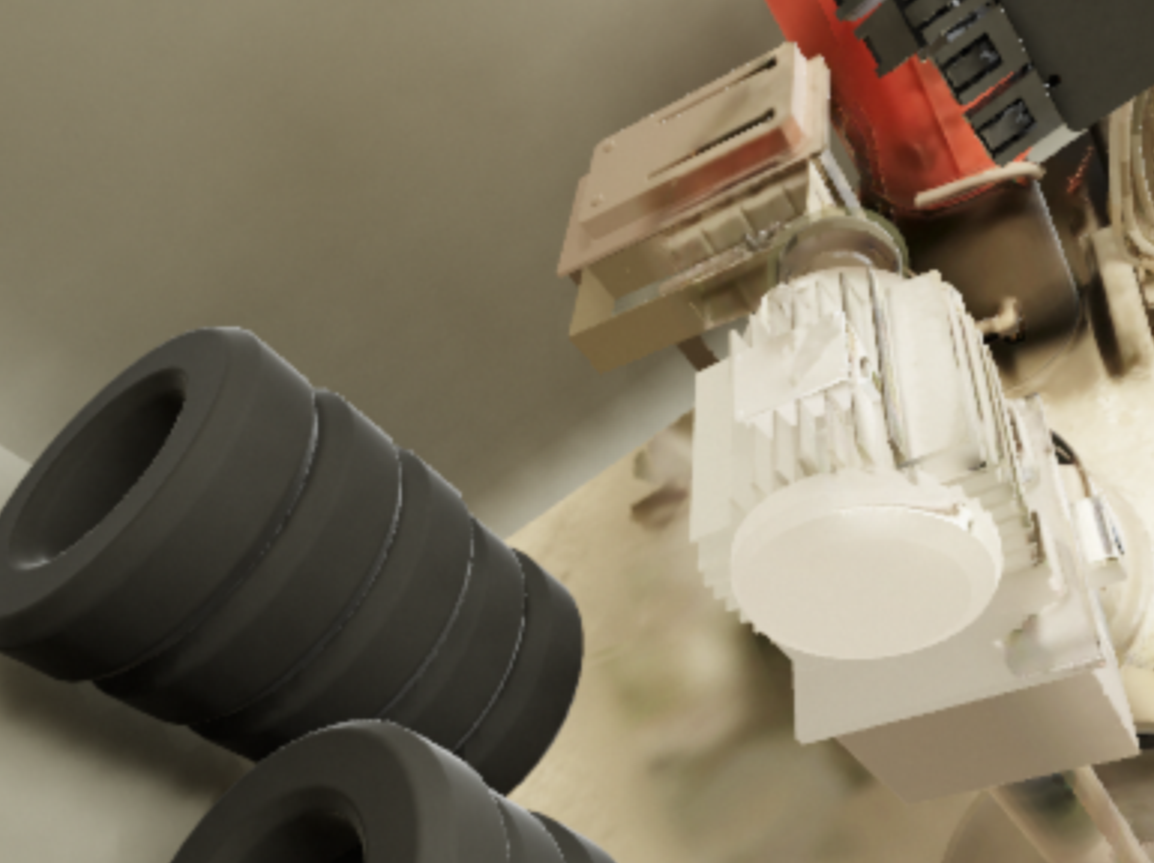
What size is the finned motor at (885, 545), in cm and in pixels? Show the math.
Physical span ~ 28.1 cm
Endpoints: (815, 273), (928, 712)
Span in the image = sqrt((928 - 815)**2 + (712 - 273)**2) = 453 px
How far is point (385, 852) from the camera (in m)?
1.587
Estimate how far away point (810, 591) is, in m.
0.578
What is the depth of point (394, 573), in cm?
204.0
